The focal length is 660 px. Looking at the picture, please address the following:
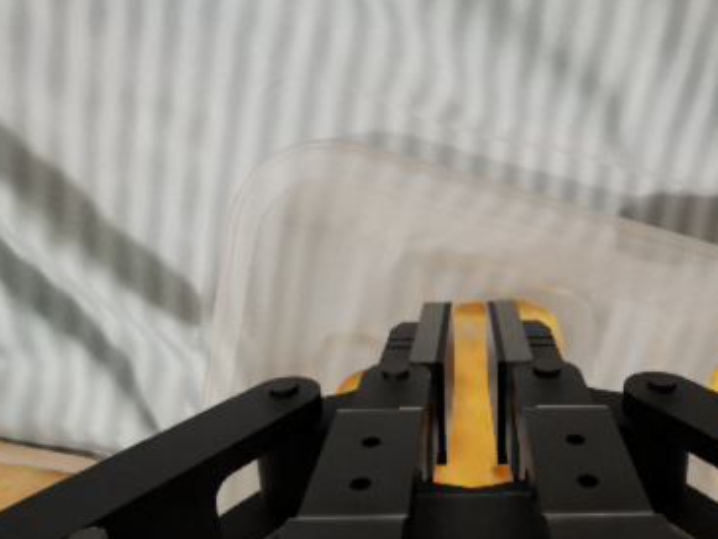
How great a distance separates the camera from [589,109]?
0.219m

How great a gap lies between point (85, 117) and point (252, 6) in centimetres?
7.3

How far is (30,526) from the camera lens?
8.5 centimetres

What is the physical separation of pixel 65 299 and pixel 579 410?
9.21 inches

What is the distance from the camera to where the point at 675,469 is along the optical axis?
101 millimetres

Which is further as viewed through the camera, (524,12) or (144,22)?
(144,22)

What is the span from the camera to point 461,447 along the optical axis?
251mm

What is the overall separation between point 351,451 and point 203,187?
186 millimetres

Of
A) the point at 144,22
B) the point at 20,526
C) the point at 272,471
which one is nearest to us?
the point at 20,526

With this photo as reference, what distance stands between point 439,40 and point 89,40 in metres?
0.118

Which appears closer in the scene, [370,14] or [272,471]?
[272,471]

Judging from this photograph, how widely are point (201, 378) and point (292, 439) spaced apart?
0.182 meters

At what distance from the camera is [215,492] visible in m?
0.097

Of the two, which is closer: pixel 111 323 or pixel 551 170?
pixel 551 170

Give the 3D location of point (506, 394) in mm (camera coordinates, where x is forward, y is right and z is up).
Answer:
(119, 27, -23)

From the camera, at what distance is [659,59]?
0.683ft

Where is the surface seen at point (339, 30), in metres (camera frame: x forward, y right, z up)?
(0.222, -0.005, 0.078)

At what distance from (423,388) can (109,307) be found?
0.190 metres

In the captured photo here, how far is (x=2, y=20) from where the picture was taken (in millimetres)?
242

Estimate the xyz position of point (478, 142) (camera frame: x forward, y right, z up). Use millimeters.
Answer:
(226, 42, 44)

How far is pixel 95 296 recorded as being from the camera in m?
0.267

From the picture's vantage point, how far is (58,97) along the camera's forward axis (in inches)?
9.82

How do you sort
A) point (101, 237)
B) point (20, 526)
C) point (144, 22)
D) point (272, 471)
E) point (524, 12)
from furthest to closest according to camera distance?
point (101, 237)
point (144, 22)
point (524, 12)
point (272, 471)
point (20, 526)
